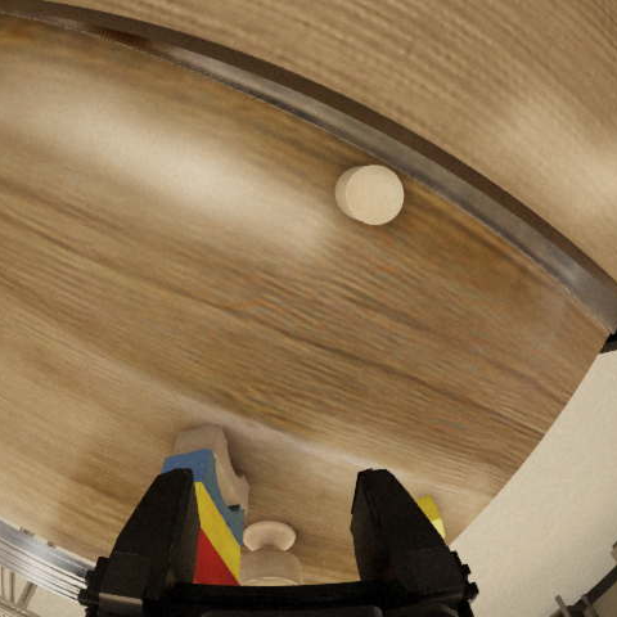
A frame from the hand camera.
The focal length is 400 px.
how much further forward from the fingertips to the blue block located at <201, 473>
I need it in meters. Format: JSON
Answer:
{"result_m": 0.07}
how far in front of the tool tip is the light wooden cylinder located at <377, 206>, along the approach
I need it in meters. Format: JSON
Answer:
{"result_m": 0.09}
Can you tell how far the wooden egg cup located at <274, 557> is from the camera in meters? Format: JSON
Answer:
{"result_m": 0.24}
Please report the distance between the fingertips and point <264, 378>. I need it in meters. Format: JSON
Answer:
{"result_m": 0.12}
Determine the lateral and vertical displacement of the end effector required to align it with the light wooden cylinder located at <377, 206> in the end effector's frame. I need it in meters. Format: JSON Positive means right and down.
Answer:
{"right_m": 0.05, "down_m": -0.08}
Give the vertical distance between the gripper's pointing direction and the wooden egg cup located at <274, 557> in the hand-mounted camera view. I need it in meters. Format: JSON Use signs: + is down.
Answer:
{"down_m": 0.15}
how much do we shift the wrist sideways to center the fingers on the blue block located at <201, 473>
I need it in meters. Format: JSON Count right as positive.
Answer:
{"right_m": -0.04}
